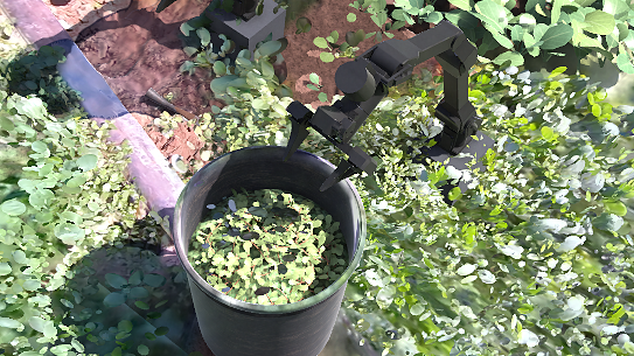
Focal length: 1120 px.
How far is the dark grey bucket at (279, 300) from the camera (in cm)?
198.1
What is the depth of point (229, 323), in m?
2.029
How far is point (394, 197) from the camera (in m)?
2.383
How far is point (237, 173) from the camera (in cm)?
213.5
